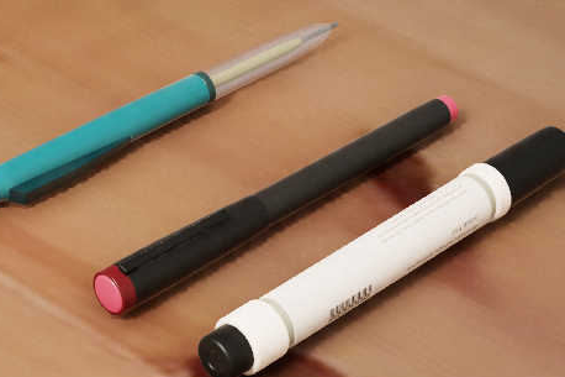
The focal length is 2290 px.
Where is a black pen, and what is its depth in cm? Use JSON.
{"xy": [159, 260], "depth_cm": 62.4}
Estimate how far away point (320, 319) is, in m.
0.610
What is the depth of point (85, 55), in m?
0.729
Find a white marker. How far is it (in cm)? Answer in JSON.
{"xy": [362, 278], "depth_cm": 61.8}
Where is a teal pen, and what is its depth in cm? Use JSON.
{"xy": [33, 169], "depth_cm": 66.3}
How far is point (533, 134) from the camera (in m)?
0.669
